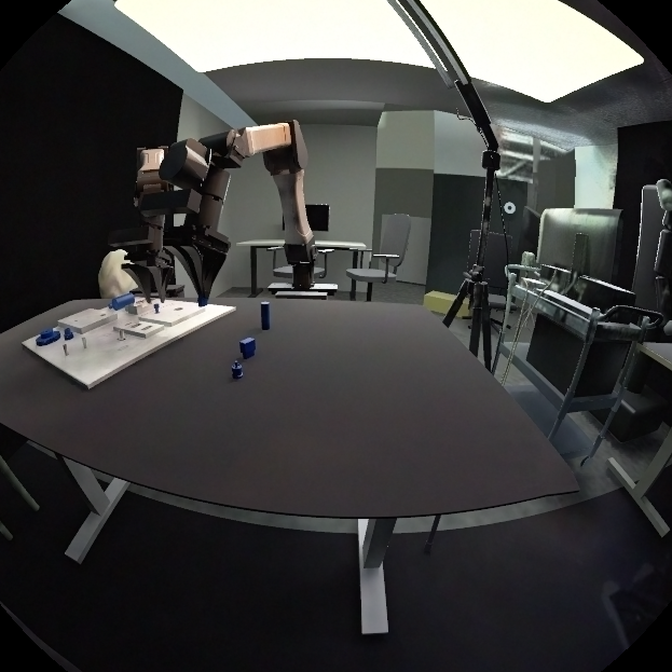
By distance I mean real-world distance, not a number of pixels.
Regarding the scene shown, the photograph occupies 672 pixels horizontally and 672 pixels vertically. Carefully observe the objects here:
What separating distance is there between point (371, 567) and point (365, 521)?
186 millimetres

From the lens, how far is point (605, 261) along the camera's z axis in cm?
80.3

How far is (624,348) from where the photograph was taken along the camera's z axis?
78.9 cm

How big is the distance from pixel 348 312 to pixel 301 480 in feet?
1.52

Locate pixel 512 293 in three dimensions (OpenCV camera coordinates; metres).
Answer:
(0.888, -0.212, 1.287)

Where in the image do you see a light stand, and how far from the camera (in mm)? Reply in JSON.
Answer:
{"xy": [428, 30], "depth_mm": 385}

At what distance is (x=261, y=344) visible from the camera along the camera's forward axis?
462 mm

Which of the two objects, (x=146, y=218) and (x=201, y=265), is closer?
(x=201, y=265)

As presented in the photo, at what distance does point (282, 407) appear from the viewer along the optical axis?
0.31m

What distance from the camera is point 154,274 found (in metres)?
0.50

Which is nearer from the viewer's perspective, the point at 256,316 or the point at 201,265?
the point at 201,265

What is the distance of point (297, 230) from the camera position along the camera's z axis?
0.72m

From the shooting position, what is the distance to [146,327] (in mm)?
475

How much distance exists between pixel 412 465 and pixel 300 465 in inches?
3.75

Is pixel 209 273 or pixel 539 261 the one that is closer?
pixel 209 273

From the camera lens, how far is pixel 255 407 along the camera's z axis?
30.3 centimetres

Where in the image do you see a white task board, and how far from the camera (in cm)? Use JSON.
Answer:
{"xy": [136, 326], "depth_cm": 48.8}

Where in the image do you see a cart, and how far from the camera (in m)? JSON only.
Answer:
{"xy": [554, 356], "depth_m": 0.971}

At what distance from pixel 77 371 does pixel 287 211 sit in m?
0.58

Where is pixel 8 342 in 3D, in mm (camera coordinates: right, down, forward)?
(-813, 14, 401)
